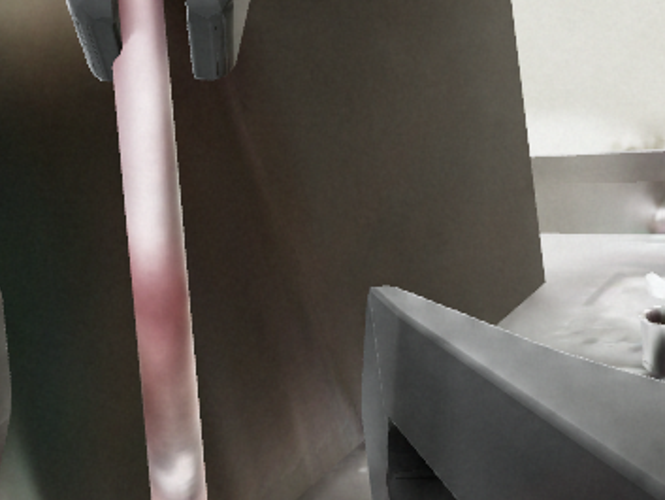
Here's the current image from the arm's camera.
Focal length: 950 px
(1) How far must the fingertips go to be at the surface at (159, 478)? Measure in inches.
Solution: Close to 1.0 inches.
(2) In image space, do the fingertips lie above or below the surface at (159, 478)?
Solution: The fingertips appear above the surface at (159, 478) in the image.
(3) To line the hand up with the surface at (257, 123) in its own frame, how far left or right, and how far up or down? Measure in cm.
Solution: The in-plane displacement from the gripper axis to the surface at (257, 123) amounts to 1.3 centimetres to the right and 4.5 centimetres down.
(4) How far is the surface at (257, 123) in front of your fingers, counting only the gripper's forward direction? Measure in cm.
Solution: Something like 19.9 centimetres.
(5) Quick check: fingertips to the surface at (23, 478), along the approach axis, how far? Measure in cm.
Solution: 9.7 centimetres in the pointing direction.
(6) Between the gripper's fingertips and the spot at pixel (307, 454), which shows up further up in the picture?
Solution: In the picture, the gripper's fingertips appear further up.
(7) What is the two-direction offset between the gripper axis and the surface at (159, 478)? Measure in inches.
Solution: The in-plane displacement from the gripper axis to the surface at (159, 478) amounts to 0.2 inches to the left and 1.0 inches down.
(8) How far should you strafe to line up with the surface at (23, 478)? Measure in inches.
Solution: For the surface at (23, 478): 1.7 inches to the left.
